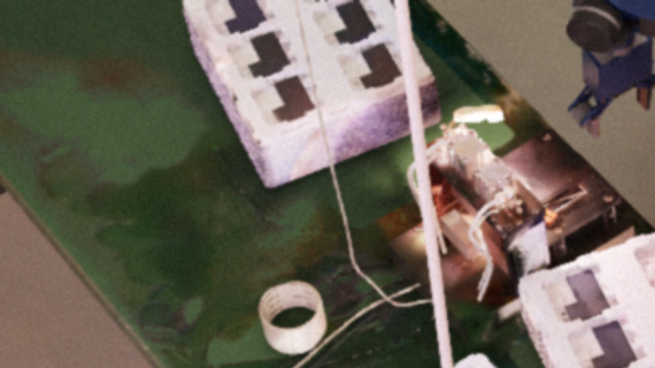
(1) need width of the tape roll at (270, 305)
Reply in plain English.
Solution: The tape roll at (270, 305): about 0.09 metres.
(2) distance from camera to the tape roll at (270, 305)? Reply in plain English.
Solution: The depth is 3.94 metres.
